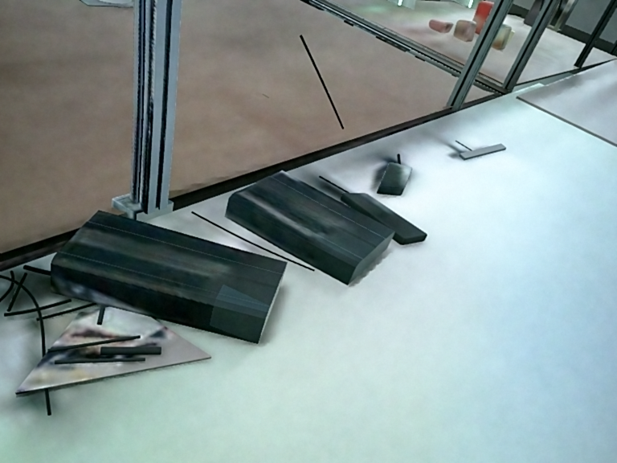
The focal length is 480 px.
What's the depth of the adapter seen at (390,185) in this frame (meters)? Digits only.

1.00

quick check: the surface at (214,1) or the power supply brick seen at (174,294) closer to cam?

power supply brick seen at (174,294)

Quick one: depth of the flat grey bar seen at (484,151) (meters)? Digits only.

1.33

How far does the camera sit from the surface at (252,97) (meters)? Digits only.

1.22

